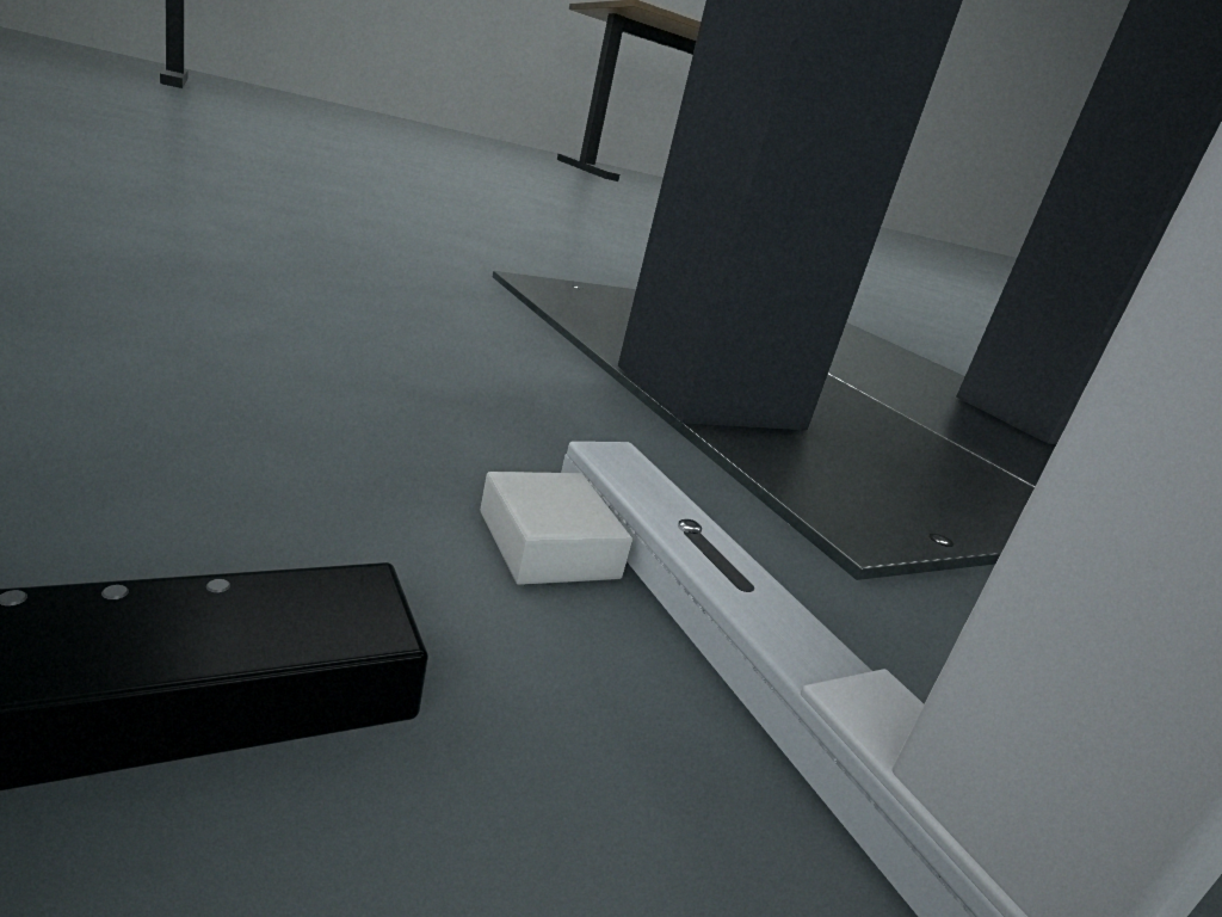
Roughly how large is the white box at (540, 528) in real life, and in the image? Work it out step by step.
Real size ≈ 7.8 cm
Edge pixels: (489, 528), (624, 528)
Size in pixels = 624 − 489 = 135 px
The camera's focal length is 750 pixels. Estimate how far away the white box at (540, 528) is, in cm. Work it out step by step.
Depth = focal length × real size / size in pixels = 750 × 7.8 / 135 = 43.3 cm
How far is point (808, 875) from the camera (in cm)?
27.3
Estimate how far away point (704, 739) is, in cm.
32.4
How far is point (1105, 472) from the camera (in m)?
0.208
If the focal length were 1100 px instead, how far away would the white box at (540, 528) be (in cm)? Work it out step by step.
Depth = focal length × real size / size in pixels = 1100 × 7.8 / 135 = 63.6 cm
